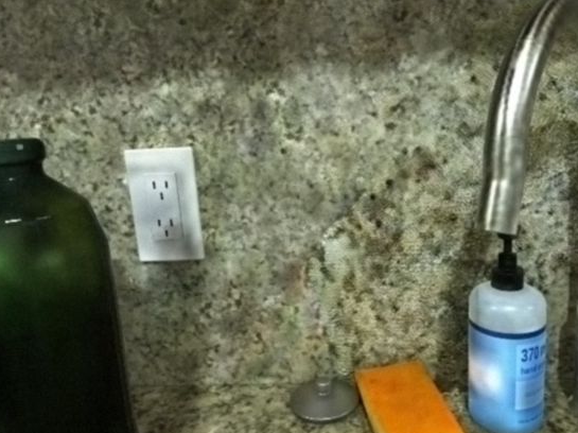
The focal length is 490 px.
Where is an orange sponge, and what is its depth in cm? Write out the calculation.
Position in the image: (391, 403)
Opposite edges: (371, 428), (445, 402)
Apparent span = √((445 - 371)² + (428 - 402)²) = 78 px
Real span ≈ 7.2 cm
Depth = focal length × real span / apparent span = 490 × 7.2 / 78 = 45.2 cm
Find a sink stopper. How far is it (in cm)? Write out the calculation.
Position in the image: (330, 402)
Opposite edges: (293, 413), (356, 388)
Apparent span = √((356 - 293)² + (413 - 388)²) = 68 px
Real span ≈ 6.9 cm
Depth = focal length × real span / apparent span = 490 × 6.9 / 68 = 49.7 cm
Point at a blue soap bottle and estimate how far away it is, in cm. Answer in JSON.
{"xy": [506, 297], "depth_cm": 41.0}
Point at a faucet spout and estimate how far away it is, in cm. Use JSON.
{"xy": [497, 172], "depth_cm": 26.3}
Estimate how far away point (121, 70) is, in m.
0.469
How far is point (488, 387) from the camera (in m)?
0.423
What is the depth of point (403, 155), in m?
0.469
